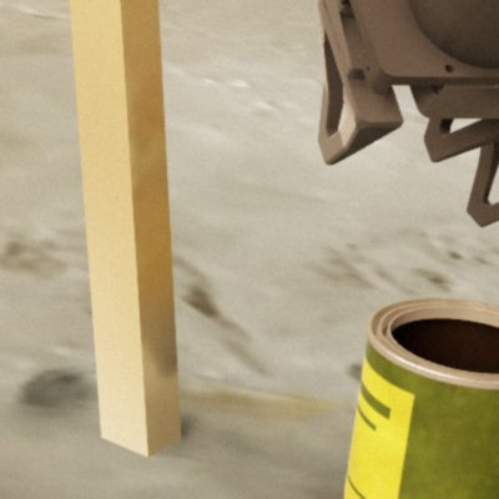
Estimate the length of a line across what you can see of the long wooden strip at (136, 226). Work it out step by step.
Actual size ≈ 4.3 cm
Endpoints: (86, 229), (169, 225)
Size in pixels = √((169 − 86)² + (229 − 225)²) = 83 px
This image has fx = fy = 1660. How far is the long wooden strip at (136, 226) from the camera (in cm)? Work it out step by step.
Depth = focal length × actual size / size in pixels = 1660 × 4.3 / 83 = 86.0 cm
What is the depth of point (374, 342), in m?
0.793
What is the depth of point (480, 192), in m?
0.964
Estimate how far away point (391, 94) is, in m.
0.685
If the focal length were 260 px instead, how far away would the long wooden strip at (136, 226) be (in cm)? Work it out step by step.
Depth = focal length × actual size / size in pixels = 260 × 4.3 / 83 = 13.5 cm
